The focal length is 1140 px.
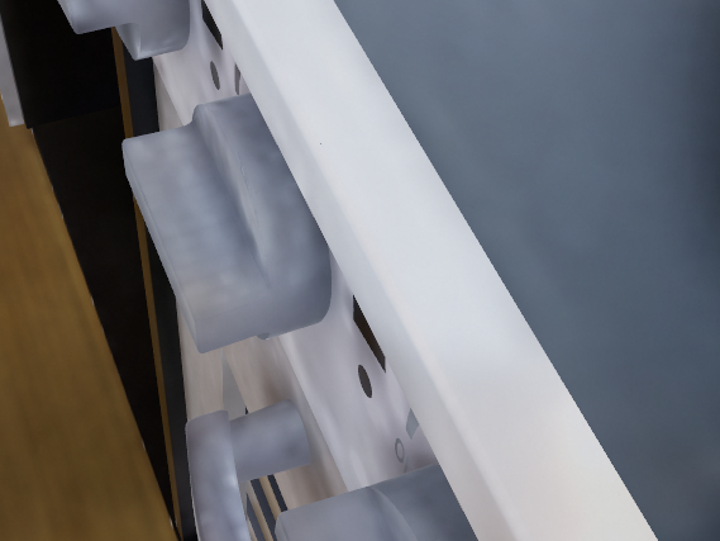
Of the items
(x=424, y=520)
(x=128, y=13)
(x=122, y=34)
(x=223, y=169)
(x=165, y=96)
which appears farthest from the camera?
(x=165, y=96)

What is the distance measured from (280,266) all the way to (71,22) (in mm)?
69

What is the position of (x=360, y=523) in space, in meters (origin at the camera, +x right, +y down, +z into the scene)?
(0.000, 0.032, 0.145)

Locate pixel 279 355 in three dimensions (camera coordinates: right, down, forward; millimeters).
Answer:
(-17, 18, 244)

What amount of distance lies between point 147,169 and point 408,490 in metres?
0.073

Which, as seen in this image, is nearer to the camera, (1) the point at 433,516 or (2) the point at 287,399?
(1) the point at 433,516

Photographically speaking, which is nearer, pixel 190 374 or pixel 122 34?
pixel 122 34

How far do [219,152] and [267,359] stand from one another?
0.090 m

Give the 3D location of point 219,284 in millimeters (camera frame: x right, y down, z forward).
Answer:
(-21, 2, 169)

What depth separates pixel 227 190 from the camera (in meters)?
0.178

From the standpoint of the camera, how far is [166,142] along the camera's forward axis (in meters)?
0.186

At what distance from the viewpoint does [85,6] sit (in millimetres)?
202

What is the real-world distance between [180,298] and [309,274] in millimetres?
20

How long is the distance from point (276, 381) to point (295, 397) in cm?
1.6

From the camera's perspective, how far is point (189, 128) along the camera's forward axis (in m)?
0.188

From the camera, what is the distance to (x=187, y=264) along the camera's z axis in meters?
0.171

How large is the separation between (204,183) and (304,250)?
0.96 inches

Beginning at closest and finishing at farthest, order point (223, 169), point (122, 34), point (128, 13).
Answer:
point (223, 169) → point (128, 13) → point (122, 34)

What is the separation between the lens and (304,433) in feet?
0.787

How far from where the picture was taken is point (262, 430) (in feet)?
0.784

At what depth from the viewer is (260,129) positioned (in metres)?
0.169

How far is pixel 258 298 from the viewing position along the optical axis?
0.168 metres
